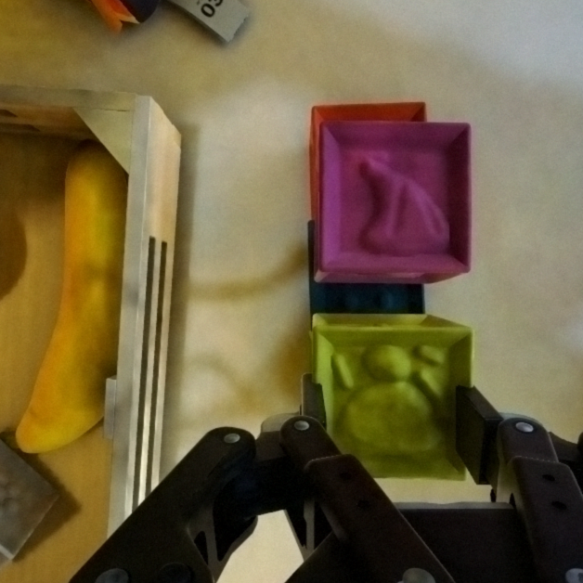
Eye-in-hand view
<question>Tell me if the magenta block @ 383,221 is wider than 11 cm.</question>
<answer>no</answer>
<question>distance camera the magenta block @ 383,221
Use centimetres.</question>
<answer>about 16.2 cm</answer>
